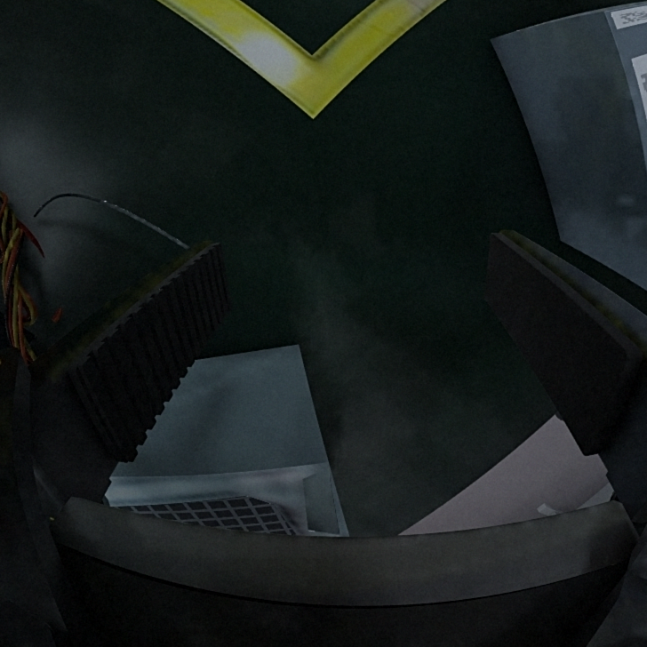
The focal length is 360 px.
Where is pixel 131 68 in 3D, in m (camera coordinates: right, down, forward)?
(-0.100, -0.124, 0.132)

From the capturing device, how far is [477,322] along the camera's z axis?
230 mm

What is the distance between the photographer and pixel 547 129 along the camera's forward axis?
0.15 meters

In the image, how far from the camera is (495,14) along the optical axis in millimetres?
130

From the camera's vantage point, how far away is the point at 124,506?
0.516 ft

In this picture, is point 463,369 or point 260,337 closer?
point 260,337

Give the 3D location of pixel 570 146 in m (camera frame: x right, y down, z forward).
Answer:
(0.123, -0.092, 0.139)

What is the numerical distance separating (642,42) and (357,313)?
0.21 metres

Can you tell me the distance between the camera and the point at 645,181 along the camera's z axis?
0.330ft

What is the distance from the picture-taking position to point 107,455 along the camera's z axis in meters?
0.05

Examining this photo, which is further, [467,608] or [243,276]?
[243,276]

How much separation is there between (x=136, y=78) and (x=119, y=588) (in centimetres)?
19.9

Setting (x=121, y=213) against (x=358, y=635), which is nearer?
(x=358, y=635)

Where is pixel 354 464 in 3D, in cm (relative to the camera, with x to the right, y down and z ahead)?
(2.4, 11.9, 28.8)

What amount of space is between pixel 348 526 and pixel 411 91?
0.39 m

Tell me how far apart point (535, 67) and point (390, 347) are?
7.36 inches

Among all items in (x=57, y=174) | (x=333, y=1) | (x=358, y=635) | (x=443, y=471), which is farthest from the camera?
(x=443, y=471)

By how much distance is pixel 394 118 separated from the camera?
161 millimetres

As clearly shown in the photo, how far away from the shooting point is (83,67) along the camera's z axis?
126 millimetres

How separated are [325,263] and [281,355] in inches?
2.37

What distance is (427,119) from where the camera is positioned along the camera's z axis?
0.532 feet

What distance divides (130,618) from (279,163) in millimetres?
182

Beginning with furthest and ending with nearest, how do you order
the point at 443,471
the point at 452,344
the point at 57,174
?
1. the point at 443,471
2. the point at 452,344
3. the point at 57,174
